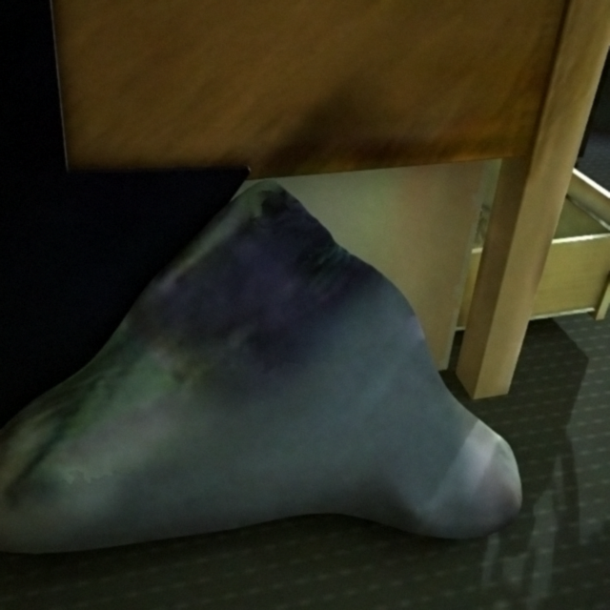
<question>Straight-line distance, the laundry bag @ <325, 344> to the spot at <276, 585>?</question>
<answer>Estimated: 28.7 centimetres.</answer>
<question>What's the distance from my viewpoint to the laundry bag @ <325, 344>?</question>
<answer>71.8 centimetres or so.</answer>
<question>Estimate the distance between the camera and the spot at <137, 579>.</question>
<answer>It's roughly 72.3 centimetres from the lens.</answer>
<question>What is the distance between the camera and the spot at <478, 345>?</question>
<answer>92.3 centimetres, roughly.</answer>
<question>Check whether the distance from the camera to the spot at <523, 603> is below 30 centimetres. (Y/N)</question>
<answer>N.</answer>
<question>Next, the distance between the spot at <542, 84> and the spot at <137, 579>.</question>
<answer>Straight line: 73.0 centimetres.</answer>
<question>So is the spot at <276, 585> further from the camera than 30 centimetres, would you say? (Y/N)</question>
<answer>Y.</answer>
